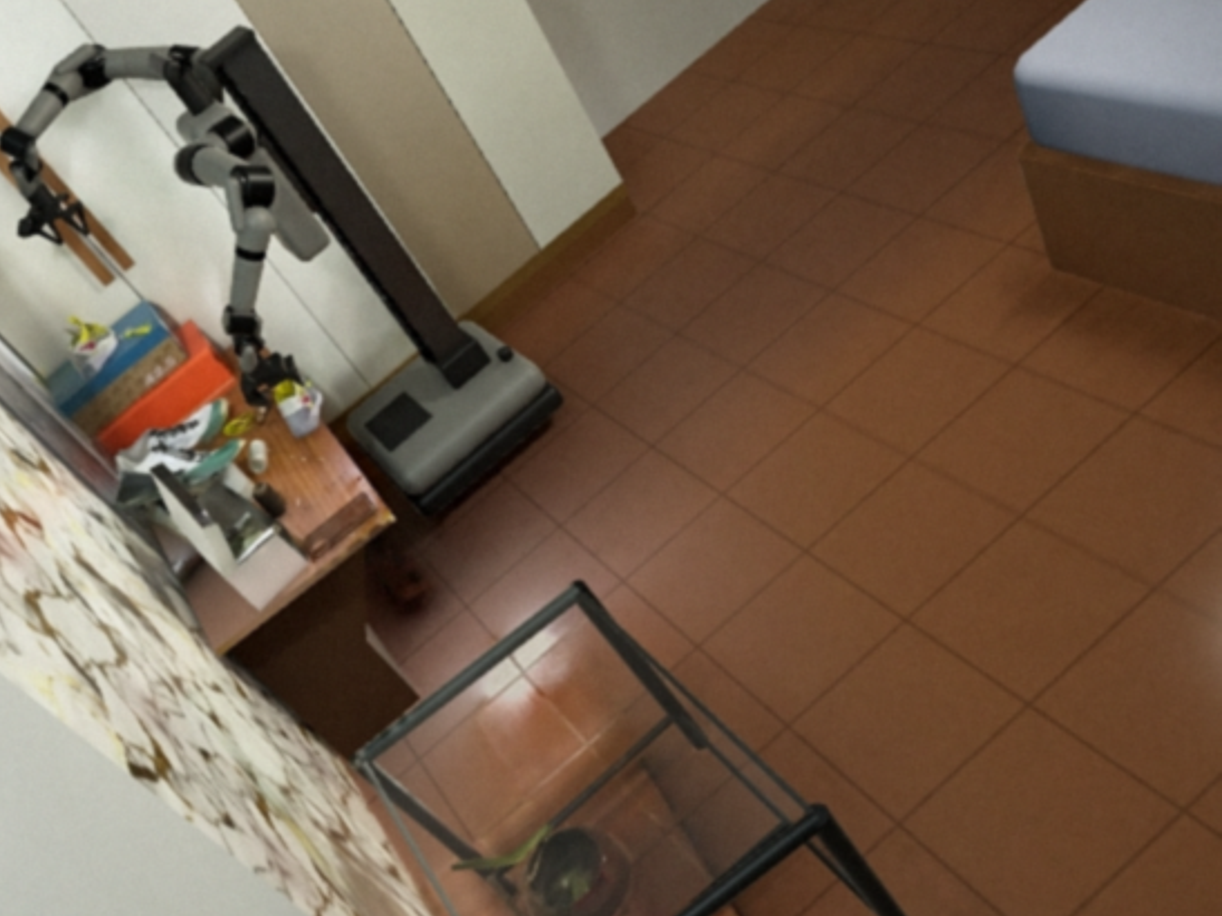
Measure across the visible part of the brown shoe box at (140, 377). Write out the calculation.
True size: about 33.2 cm
Endpoints: (83, 432), (178, 342)
Apparent size = sqrt((178 - 83)^2 + (432 - 342)^2) = 131 px
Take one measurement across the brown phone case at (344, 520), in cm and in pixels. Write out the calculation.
True size: about 16.3 cm
Endpoints: (308, 550), (371, 500)
Apparent size = sqrt((371 - 308)^2 + (550 - 500)^2) = 80 px
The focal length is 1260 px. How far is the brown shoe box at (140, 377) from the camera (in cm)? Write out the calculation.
Depth = focal length * true size / apparent size = 1260 * 33.2 / 131 = 319.3 cm
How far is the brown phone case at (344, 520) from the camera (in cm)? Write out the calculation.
Depth = focal length * true size / apparent size = 1260 * 16.3 / 80 = 256.7 cm
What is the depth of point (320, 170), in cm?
297.3
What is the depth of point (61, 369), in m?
3.26
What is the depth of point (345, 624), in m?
2.73
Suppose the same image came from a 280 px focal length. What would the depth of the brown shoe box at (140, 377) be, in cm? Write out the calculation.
Depth = focal length * true size / apparent size = 280 * 33.2 / 131 = 71.0 cm
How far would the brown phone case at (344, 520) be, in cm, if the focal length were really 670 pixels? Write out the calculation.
Depth = focal length * true size / apparent size = 670 * 16.3 / 80 = 136.5 cm
